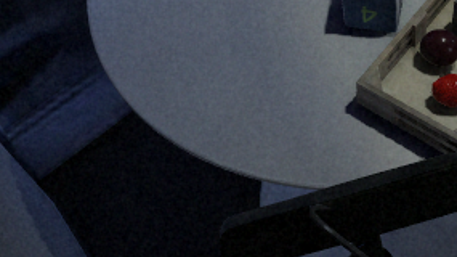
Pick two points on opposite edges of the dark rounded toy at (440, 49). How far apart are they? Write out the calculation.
Physical size ≈ 5.0 cm
Opposite edges: (440, 29), (440, 65)
Apparent size = 65 - 29 = 36 px
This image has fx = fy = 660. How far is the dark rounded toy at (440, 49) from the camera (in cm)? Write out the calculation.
Distance = focal length × physical size / apparent size = 660 × 5.0 / 36 = 91.7 cm
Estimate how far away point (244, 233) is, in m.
0.422
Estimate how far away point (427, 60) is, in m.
0.932
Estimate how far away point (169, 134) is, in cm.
97.3
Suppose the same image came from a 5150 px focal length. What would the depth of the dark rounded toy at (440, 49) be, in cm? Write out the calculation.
Distance = focal length × physical size / apparent size = 5150 × 5.0 / 36 = 715.3 cm
